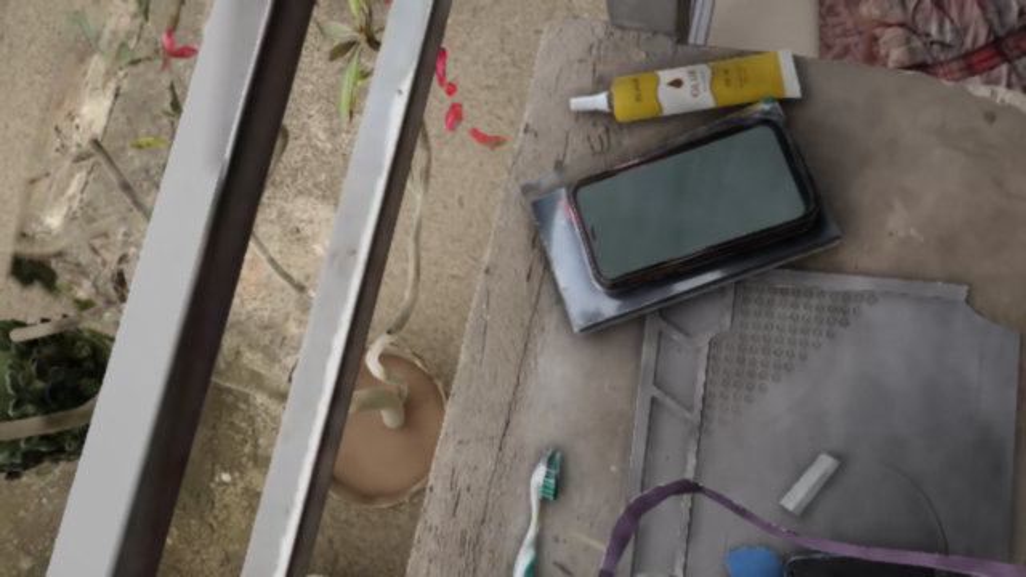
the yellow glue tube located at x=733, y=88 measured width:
3.0 cm
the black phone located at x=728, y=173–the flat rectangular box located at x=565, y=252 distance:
11.8 cm
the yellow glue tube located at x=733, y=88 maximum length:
12.3 cm
